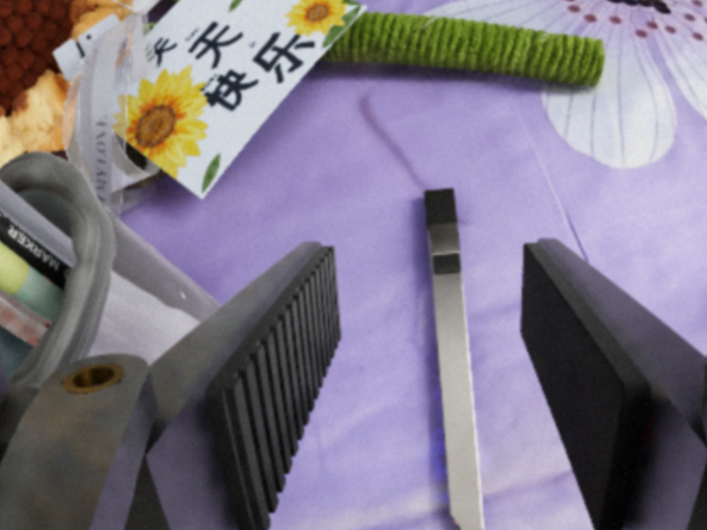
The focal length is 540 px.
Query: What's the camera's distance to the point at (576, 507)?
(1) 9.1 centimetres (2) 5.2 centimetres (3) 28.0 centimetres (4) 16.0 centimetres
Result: 4
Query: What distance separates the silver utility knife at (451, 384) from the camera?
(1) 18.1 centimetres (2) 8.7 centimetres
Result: 1
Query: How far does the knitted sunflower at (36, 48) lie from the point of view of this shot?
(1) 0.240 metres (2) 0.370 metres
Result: 1
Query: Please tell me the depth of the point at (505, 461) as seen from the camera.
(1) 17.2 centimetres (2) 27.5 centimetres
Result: 1
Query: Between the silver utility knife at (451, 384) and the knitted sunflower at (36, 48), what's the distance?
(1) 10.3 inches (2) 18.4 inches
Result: 1
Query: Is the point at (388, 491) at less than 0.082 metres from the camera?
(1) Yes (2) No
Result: 2
